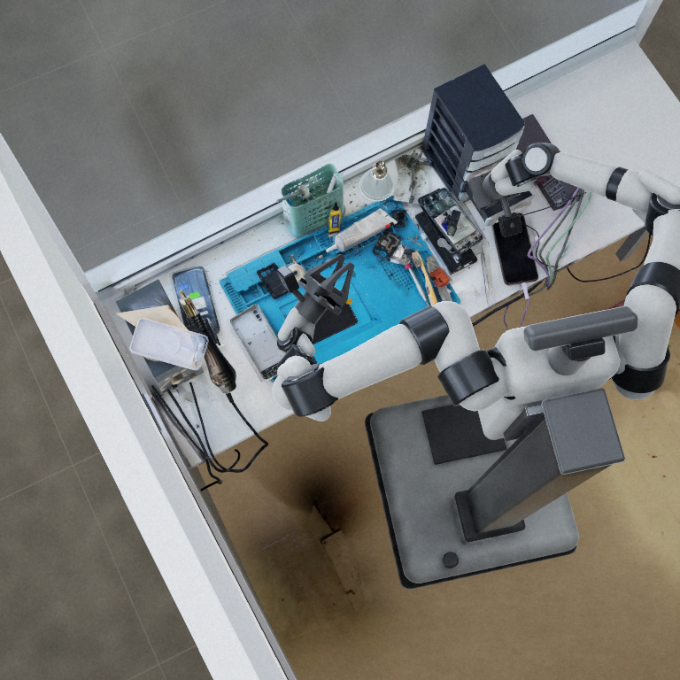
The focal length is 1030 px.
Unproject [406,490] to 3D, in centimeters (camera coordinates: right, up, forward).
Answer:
(17.6, -39.7, 270.2)

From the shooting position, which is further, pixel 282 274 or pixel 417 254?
pixel 417 254

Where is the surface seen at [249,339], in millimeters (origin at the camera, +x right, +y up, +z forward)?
(-202, 1, 2286)

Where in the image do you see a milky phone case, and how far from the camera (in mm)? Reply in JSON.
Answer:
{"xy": [181, 343], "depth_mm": 2099}

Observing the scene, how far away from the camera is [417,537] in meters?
2.668

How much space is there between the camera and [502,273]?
2345mm

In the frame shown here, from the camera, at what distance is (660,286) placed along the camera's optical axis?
1.683 metres

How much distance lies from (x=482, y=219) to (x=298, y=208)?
16.66 inches

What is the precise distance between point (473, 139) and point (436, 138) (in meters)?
0.190

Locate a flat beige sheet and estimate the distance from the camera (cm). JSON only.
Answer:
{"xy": [154, 312], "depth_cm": 211.7}

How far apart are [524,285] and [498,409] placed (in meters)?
0.504

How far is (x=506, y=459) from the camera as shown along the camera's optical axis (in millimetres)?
2087

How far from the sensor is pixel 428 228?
93.58 inches

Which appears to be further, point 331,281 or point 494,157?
point 494,157

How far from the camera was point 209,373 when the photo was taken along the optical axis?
2.174 metres

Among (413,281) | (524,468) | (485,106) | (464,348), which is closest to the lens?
(464,348)

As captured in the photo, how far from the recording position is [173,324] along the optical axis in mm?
2111

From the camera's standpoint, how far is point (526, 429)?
194.8 cm

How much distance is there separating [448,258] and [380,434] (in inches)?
23.92
